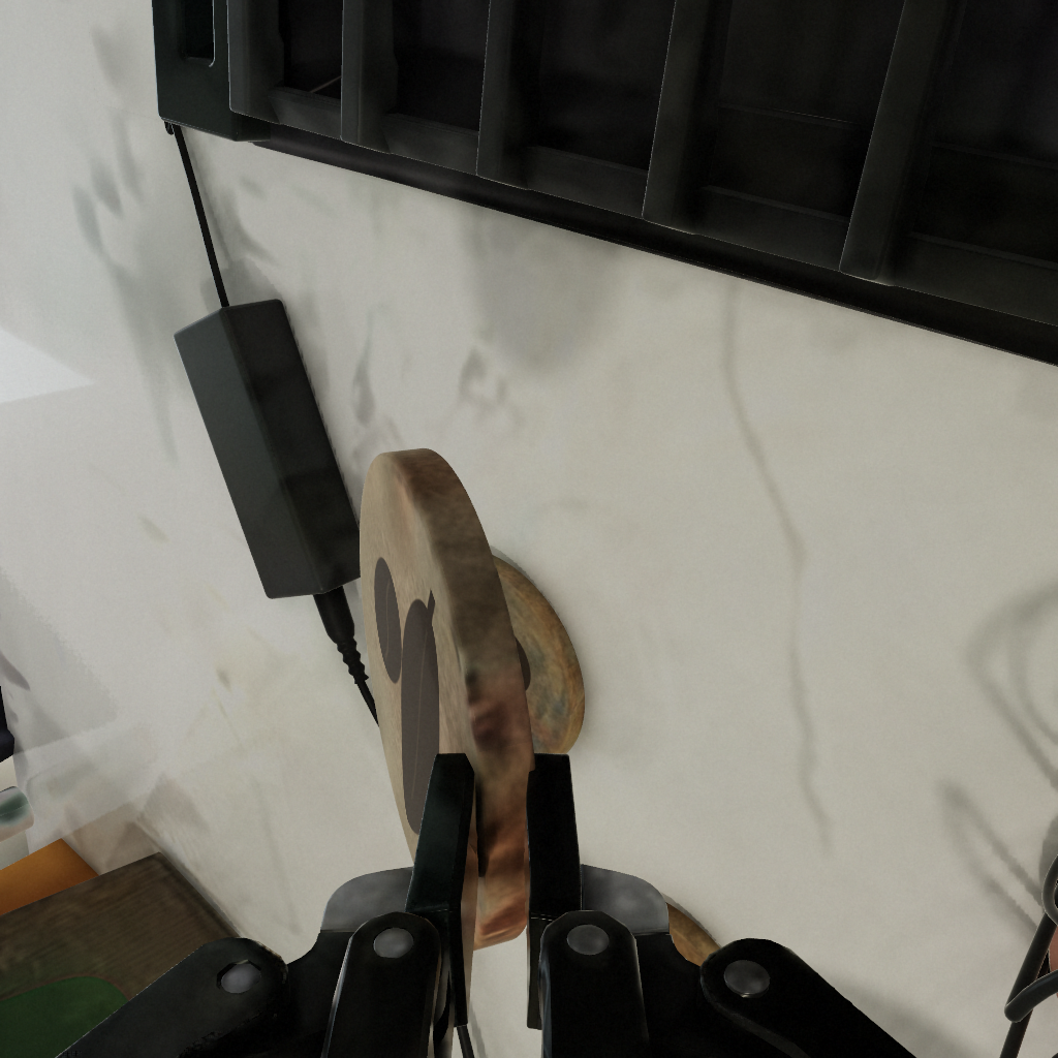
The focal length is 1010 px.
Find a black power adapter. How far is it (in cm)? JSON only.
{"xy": [249, 441], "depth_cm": 42.8}
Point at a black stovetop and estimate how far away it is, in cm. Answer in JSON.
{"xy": [994, 283], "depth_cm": 22.9}
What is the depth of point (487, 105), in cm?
29.3
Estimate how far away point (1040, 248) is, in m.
0.240
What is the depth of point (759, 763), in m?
0.343
